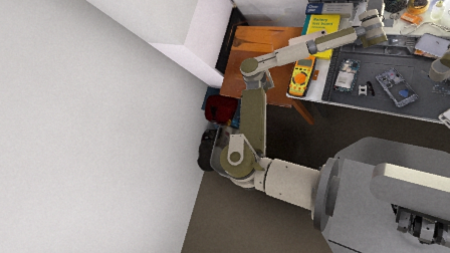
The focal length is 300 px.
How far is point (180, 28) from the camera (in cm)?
141.1
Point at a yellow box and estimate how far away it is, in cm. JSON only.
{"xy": [312, 24], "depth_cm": 133.9}
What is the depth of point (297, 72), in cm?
129.4
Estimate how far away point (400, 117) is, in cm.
175.9
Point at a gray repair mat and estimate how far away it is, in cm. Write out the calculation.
Position in the image: (399, 44)
Edges: (396, 113), (410, 35)
Size in the image = √((410 − 396)² + (113 − 35)²) = 79 px
Real size ≈ 30.9 cm
Distance from the camera = focal length × real size / size in the image = 300 × 30.9 / 79 = 117.3 cm
